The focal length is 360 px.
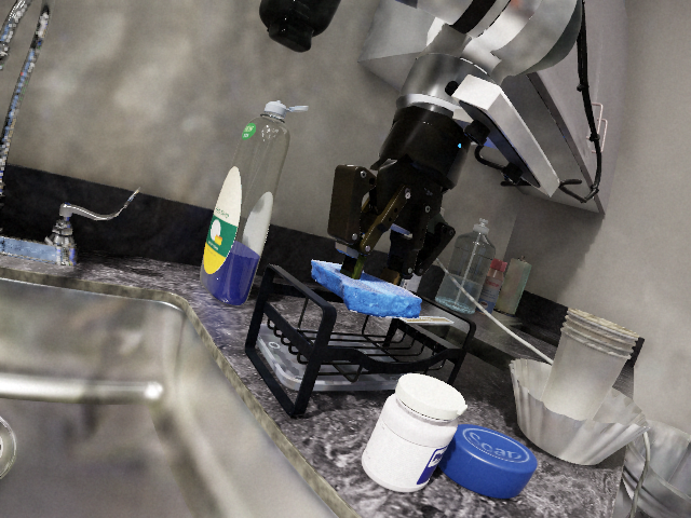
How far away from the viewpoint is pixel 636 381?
0.838 meters

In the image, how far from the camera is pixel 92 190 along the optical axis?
40.7 centimetres

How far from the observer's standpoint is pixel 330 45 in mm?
590

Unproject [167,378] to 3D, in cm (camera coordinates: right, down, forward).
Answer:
(-22.8, 15.3, 40.1)

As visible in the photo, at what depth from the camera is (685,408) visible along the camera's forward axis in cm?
68.5

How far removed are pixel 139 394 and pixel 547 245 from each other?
1291mm

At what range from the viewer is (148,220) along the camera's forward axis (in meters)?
0.475

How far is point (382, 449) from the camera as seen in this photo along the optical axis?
0.626 ft

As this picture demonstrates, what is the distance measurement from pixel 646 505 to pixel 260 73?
107.4 centimetres

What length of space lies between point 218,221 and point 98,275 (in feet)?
0.549

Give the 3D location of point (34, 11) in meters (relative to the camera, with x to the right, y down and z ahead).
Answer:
(-0.434, -0.345, 0.270)

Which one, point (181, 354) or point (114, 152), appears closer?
point (181, 354)

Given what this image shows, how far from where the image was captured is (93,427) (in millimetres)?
295

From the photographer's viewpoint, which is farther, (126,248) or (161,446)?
(126,248)

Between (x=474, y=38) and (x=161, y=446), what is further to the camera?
(x=161, y=446)

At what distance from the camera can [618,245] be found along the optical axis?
3.154 ft

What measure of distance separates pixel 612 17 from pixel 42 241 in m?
1.466
